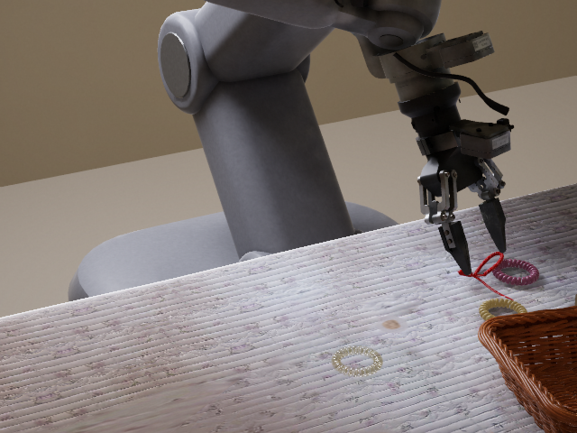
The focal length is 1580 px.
Where along the depth axis is the translucent coil hair tie seen at (375, 365), counting from the camera?
164cm

checking depth order, pixel (296, 224) or the purple coil hair tie seen at (533, 277) nearer the camera?
the purple coil hair tie seen at (533, 277)

Along the viewing direction, how far away is the cream coil hair tie seen at (517, 307)?
176cm

What's the camera depth reading for pixel (546, 314)?
164cm

ok so pixel (432, 73) and pixel (228, 86), which one is further away from the camera in this shot
pixel (228, 86)

Guess how far pixel (380, 74) is from the lens.
173cm

